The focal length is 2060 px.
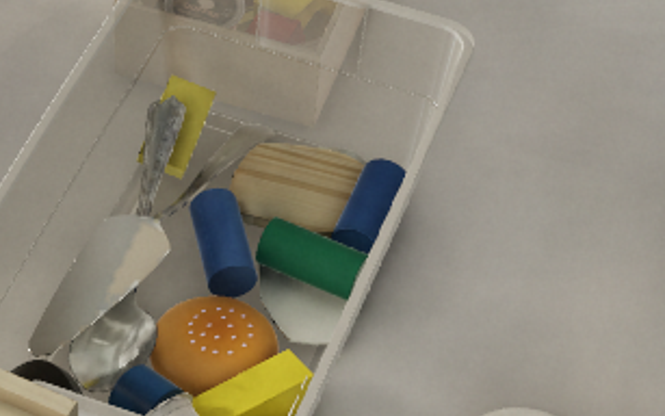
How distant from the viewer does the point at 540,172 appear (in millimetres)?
1261

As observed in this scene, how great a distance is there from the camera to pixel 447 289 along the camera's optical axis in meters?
1.195

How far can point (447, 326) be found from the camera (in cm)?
117.8

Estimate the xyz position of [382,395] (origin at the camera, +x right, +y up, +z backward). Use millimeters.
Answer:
(27, -104, -1142)

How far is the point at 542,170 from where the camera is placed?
126.3cm

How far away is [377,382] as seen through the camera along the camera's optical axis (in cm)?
114.8

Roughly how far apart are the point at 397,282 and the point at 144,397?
0.594 ft

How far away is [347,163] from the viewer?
4.051 ft

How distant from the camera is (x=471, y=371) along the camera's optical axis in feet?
3.797

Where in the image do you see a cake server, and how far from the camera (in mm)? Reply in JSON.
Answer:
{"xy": [124, 243], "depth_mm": 1164}

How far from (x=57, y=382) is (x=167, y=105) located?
223 millimetres

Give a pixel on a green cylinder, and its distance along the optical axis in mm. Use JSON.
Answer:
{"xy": [278, 250], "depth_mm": 1168}

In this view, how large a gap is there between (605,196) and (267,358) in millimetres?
249

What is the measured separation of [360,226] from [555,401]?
0.147 m

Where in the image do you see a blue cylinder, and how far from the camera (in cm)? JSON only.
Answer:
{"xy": [219, 256], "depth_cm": 116.0}

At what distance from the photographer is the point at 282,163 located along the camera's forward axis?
1.231m

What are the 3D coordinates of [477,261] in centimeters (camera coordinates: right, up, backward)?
(8.5, -3.1, -121.1)
